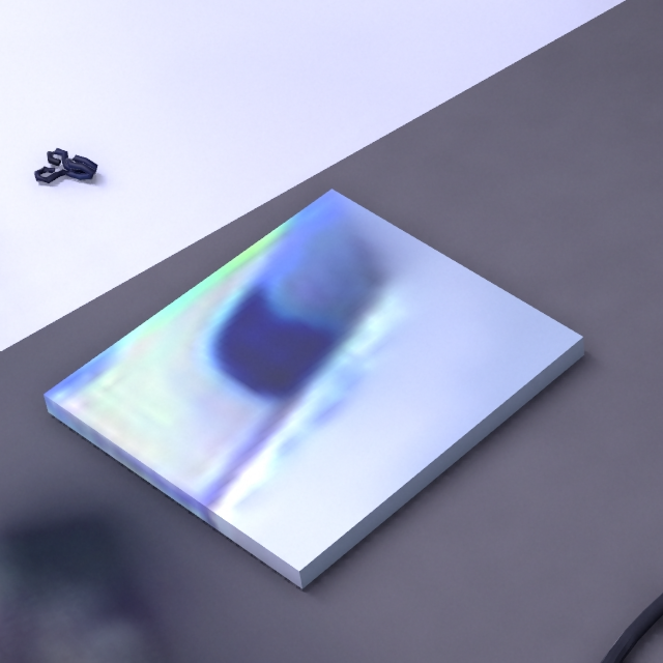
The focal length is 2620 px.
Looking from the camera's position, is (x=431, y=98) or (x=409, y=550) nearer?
(x=409, y=550)

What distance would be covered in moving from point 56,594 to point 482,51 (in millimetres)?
215

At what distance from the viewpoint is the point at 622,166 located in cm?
65.3

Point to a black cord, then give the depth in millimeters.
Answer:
[641,630], 536 millimeters

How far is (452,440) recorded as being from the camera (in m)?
0.57

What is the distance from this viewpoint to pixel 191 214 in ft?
2.10

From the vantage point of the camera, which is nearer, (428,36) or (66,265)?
(66,265)

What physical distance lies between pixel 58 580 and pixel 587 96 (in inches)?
8.17

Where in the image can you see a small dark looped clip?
(79, 166)

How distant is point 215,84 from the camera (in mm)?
679

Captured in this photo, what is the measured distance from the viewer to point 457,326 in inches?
23.56

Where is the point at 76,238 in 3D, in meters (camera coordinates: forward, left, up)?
(0.633, 0.062, 0.022)

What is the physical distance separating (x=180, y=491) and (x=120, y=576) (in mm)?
23

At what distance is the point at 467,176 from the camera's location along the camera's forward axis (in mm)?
649

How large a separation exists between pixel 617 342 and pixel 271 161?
106 mm

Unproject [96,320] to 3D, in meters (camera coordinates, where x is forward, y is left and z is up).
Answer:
(0.610, 0.055, 0.003)

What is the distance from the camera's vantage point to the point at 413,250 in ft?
2.03

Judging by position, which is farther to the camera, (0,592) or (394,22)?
(394,22)

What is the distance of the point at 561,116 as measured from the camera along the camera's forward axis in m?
0.67
